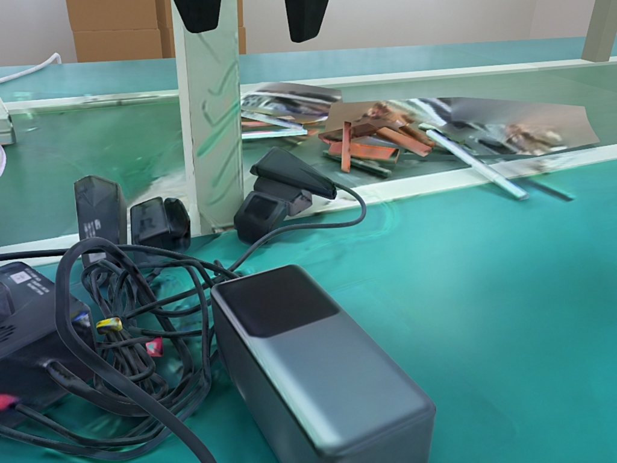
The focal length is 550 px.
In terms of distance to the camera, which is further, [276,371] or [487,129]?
[487,129]

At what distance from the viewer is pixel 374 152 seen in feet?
1.966

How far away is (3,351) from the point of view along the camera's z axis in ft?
0.838

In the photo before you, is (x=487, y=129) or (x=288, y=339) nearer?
(x=288, y=339)

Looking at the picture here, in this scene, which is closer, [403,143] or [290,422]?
[290,422]

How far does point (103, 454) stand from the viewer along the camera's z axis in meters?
0.255

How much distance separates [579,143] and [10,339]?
24.46 inches

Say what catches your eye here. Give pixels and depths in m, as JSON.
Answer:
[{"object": "grey rectangular box", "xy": [335, 407], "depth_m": 0.224}]

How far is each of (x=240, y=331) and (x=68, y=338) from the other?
0.254 feet

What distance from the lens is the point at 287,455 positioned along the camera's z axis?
24.1cm

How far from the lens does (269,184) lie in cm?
45.7

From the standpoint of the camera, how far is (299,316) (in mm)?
277

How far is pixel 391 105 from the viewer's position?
28.90 inches

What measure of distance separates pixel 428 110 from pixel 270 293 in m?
0.501

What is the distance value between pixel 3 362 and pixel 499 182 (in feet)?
1.499

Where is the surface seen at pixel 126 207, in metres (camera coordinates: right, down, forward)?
(-0.138, -0.018, 0.418)

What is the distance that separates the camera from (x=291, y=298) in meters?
0.291

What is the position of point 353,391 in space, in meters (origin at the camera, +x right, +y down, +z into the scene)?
(0.019, 0.067, 0.232)
